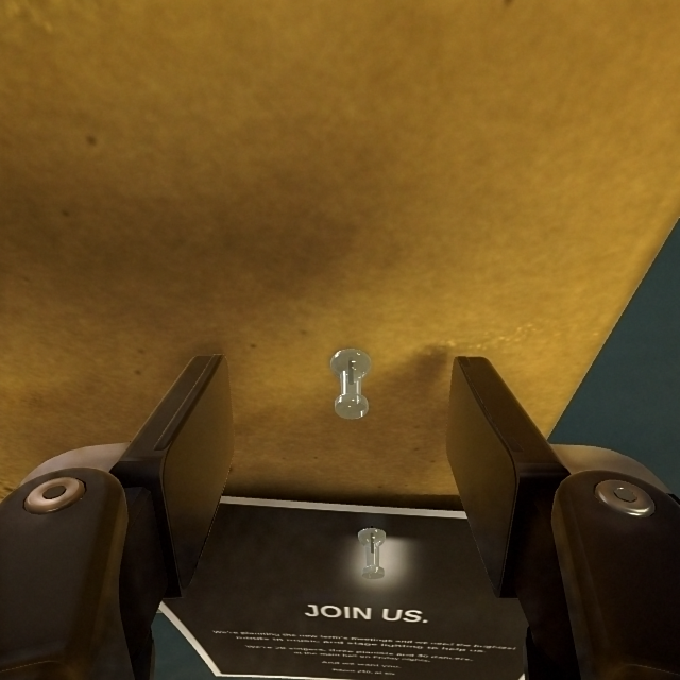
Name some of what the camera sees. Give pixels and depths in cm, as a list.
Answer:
- clear push pin (347, 366): 9.9 cm

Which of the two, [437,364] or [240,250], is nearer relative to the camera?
[240,250]

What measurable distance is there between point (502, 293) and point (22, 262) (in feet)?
0.297

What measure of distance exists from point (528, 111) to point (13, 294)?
3.84 inches

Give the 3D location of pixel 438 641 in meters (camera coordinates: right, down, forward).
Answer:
(0.056, 0.170, 0.264)

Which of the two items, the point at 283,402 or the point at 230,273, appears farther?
the point at 283,402

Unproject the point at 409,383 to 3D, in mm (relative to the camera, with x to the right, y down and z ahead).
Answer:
(17, 10, 111)

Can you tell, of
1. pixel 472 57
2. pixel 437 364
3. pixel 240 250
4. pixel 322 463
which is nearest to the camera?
pixel 472 57

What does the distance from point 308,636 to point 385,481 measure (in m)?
0.182

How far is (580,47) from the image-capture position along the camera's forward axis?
0.061 m

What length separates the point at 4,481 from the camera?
0.488 ft

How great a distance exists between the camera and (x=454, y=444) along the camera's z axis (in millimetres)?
88

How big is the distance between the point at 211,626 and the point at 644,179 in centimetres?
29.4

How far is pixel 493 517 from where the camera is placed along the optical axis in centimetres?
6.5

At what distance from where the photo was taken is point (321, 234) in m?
0.081

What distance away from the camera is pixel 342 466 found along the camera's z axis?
14.0 cm

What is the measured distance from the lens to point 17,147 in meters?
0.071

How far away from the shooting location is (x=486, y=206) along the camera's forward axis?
77 mm
